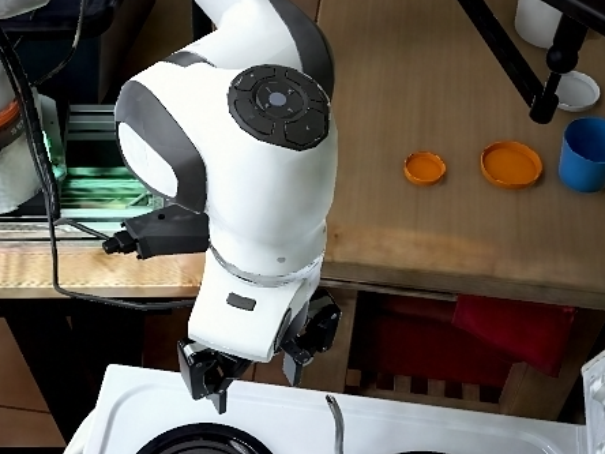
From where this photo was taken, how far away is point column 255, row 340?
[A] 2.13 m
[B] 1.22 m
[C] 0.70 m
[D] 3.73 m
C
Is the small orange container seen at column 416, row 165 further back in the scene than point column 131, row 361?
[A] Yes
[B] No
B
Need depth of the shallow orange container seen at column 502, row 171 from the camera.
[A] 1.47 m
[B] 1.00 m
A
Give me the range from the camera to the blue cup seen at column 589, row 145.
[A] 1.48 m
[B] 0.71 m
A
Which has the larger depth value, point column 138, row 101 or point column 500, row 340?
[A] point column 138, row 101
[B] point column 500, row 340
B
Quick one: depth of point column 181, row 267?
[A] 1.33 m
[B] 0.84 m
A
